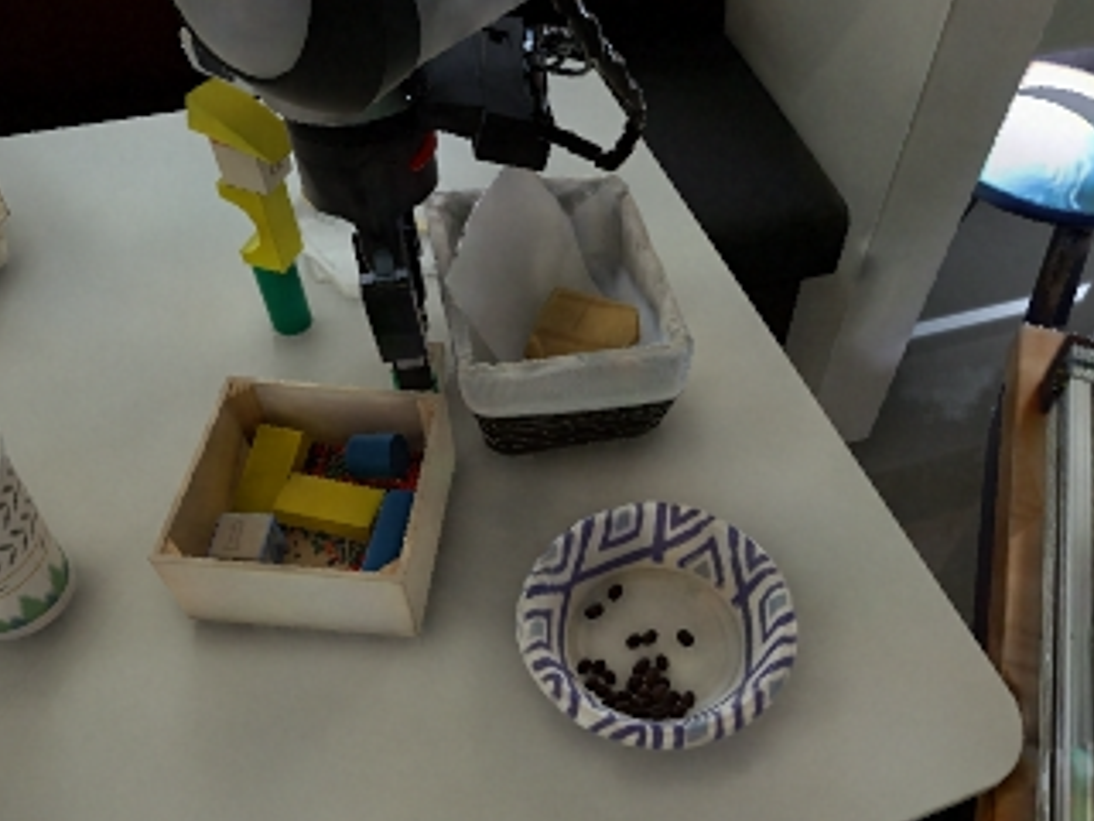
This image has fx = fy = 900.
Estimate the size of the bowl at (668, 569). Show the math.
Physical size ~ 15.1 cm
Edges: (517, 626), (796, 626)
Size in the image = 796 - 517 = 279 px
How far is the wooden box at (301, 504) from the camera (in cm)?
48.2
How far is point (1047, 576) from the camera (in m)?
0.575
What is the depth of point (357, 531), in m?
0.531
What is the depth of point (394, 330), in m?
0.503
